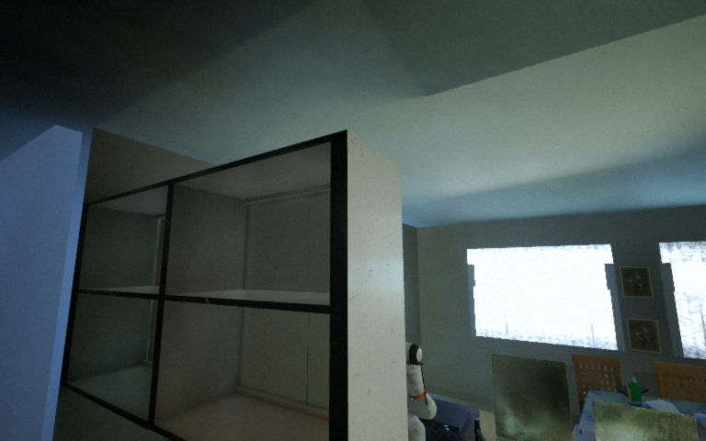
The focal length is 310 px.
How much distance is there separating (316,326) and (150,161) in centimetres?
134.6

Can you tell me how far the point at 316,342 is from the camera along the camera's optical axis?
3.331 ft

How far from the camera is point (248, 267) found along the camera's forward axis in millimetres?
1230

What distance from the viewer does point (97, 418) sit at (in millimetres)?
1392

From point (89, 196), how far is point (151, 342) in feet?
2.482

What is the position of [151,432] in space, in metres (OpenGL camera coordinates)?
(-1.019, -1.070, -1.569)

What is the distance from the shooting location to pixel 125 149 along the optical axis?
157.5 centimetres

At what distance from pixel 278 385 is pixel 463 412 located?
1.523m

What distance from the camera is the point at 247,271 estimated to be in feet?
4.033

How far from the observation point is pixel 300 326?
1.059 metres

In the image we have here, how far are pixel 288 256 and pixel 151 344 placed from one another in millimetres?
994

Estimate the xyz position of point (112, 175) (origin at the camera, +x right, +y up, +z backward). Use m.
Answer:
(-1.174, 0.218, -1.517)

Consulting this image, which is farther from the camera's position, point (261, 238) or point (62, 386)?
point (62, 386)

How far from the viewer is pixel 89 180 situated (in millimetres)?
1438

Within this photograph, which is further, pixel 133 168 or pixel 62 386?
pixel 133 168

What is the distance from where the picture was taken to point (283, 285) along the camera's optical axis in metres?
1.123
